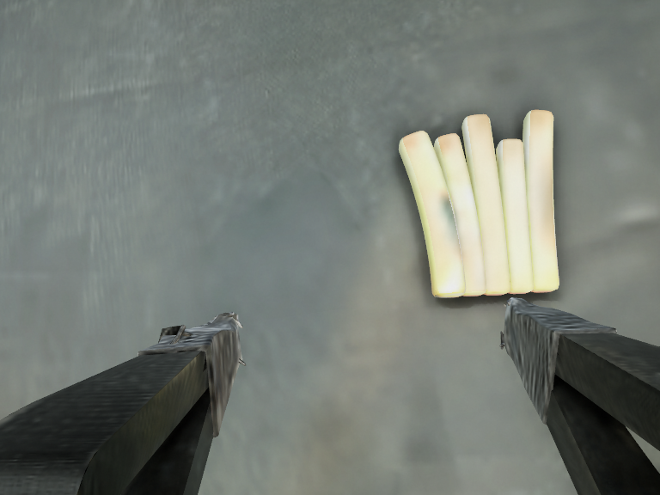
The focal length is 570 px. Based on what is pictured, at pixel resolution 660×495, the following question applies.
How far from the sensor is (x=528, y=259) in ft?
0.643

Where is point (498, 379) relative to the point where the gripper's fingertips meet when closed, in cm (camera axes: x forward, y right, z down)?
(4.8, 4.8, 2.7)

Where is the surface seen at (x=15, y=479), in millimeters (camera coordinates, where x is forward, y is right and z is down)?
(71, -39, 29)

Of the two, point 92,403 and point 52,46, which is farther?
point 52,46

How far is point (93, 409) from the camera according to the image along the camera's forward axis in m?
0.089

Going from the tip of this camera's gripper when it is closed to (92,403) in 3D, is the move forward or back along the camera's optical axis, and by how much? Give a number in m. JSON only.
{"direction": "back", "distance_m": 0.058}

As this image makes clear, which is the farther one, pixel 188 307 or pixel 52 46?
pixel 52 46

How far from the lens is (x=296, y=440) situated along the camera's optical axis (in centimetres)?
19.6

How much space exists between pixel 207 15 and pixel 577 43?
0.488 ft

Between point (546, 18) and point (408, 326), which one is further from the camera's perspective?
point (546, 18)

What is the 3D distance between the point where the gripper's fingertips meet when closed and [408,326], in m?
0.057

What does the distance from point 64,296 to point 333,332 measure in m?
0.100

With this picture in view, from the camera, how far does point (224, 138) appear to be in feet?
0.728

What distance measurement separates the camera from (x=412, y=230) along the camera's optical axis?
21.0cm

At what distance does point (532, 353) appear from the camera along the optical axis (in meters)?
0.131

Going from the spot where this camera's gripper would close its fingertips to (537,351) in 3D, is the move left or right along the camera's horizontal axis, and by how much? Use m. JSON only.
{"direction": "right", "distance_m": 0.036}

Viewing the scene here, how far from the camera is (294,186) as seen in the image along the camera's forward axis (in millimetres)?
216

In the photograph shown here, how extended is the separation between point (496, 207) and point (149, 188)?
129mm

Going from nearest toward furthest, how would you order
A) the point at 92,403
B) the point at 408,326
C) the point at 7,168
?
the point at 92,403 < the point at 408,326 < the point at 7,168

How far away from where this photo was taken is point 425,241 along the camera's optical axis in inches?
8.03

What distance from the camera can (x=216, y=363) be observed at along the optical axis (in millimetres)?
128

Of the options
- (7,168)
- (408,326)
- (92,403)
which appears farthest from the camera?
(7,168)

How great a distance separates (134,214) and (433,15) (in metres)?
0.142

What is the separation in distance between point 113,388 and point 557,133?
18.4 centimetres

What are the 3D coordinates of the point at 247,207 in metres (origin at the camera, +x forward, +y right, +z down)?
(0.215, -0.031, -0.015)

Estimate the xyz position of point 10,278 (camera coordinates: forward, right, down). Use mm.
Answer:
(213, -119, 12)

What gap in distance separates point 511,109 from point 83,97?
0.169 m
